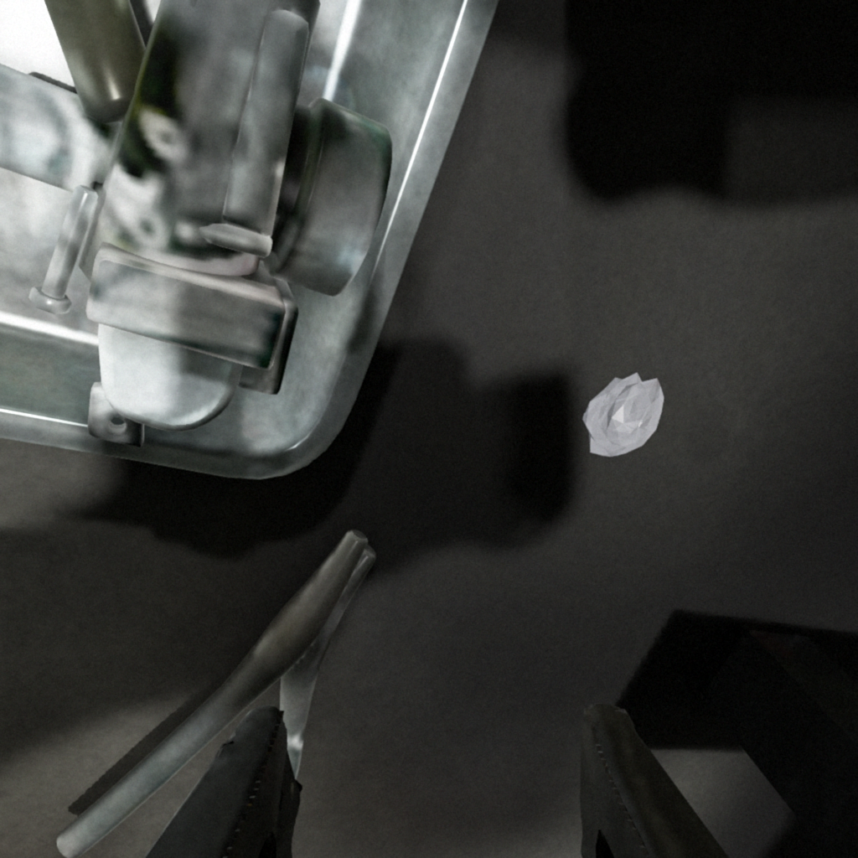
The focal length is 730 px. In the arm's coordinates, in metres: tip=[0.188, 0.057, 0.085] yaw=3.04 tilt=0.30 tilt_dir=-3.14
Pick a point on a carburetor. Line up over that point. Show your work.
Carburetor: pixel (167, 128)
Spot straight below the gripper: (292, 350)
Error right in the picture ≈ -0.023 m
Error up in the picture ≈ 0.066 m
Picture right, in the arm's axes = (cos(yaw), sin(yaw)) = (cos(3.04), sin(3.04)) = (-0.995, 0.101)
Picture up, in the arm's axes = (-sin(yaw), cos(yaw)) = (-0.101, -0.995)
Move = error right × picture right + error up × picture up = -0.023 × (-0.995, 0.101) + 0.066 × (-0.101, -0.995) = (0.016, -0.068) m
Target = tip + move = (0.188, 0.057) + (0.016, -0.068) = (0.204, -0.011) m
Length of the move = √(0.016² + (-0.068)²) = 0.070 m
Lined up to begin with (within 0.02 m)? 0.070 ≥ 0.02, so no
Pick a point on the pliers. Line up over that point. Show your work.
Pliers: pixel (310, 611)
Spot straight below the gripper: (292, 350)
Error right in the picture ≈ -0.004 m
Error up in the picture ≈ -0.098 m
Picture right, in the arm's axes = (cos(yaw), sin(yaw)) = (cos(3.04), sin(3.04)) = (-0.995, 0.101)
Picture up, in the arm's axes = (-sin(yaw), cos(yaw)) = (-0.101, -0.995)
Move = error right × picture right + error up × picture up = -0.004 × (-0.995, 0.101) + (-0.098) × (-0.101, -0.995) = (0.014, 0.097) m
Target = tip + move = (0.188, 0.057) + (0.014, 0.097) = (0.202, 0.154) m
Length of the move = √(0.014² + 0.097²) = 0.098 m
Lined up to begin with (within 0.02 m)? 0.098 ≥ 0.02, so no
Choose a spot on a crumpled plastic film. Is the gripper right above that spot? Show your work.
Crumpled plastic film: pixel (622, 411)
Spot straight below the gripper: (292, 350)
Error right in the picture ≈ 0.110 m
Error up in the picture ≈ -0.035 m
Picture right, in the arm's axes = (cos(yaw), sin(yaw)) = (cos(3.04), sin(3.04)) = (-0.995, 0.101)
Picture up, in the arm's axes = (-sin(yaw), cos(yaw)) = (-0.101, -0.995)
Move = error right × picture right + error up × picture up = 0.110 × (-0.995, 0.101) + (-0.035) × (-0.101, -0.995) = (-0.106, 0.046) m
Target = tip + move = (0.188, 0.057) + (-0.106, 0.046) = (0.082, 0.103) m
Length of the move = √((-0.106)² + 0.046²) = 0.116 m
Lined up (within 0.02 m)? 0.116 ≥ 0.02, so no
